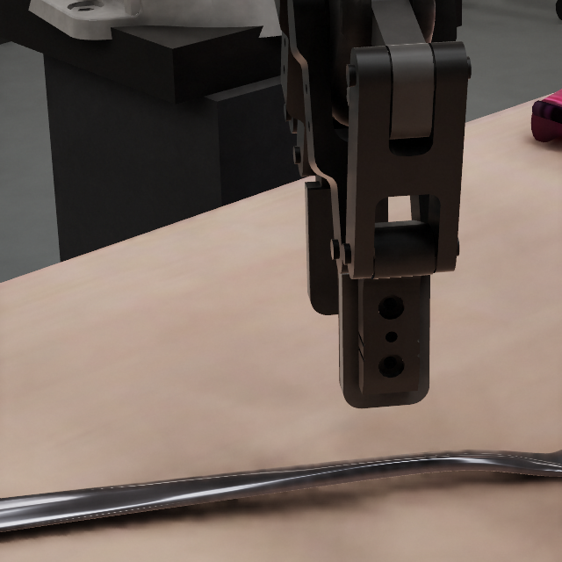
Question: How much farther from the viewer is the point at [129, 347] than the point at [339, 88]?
Answer: 154mm.

Question: Distance of the silver ladle at [158, 493] from the lens?
Answer: 525mm.

Question: Distance of the point at [552, 404] from the lens?
Answer: 581mm.

Question: The point at [448, 372] closer than 200mm to the lens?
Answer: No.

Question: In this picture, how far from the camera is the point at [214, 305]?
Answer: 654mm.

Question: Guess how far the point at [174, 445] is from the lens.
Answer: 565mm.

